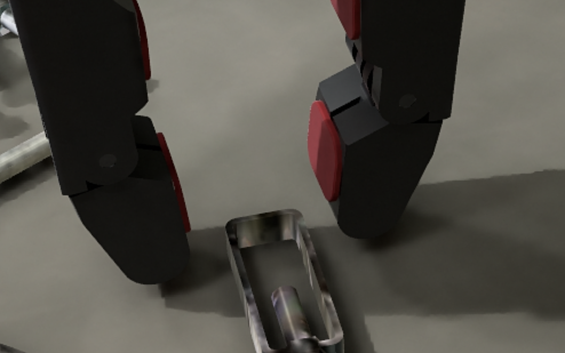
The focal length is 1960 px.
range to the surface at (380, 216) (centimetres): 72.2
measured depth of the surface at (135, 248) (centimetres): 70.0
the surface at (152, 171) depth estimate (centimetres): 68.5
